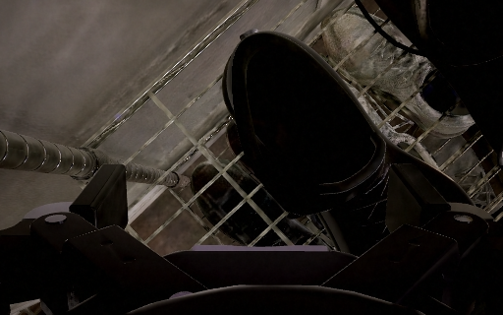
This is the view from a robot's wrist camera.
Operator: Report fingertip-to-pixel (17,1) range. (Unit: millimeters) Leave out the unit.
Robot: 176
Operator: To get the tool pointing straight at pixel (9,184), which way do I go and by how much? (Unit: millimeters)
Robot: left by 210; down by 100
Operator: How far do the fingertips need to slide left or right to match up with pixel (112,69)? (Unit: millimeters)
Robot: left by 116
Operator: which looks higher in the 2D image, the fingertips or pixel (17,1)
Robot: pixel (17,1)
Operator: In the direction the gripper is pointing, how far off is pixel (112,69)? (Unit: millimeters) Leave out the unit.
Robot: 257
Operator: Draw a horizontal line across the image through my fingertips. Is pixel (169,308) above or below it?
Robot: below
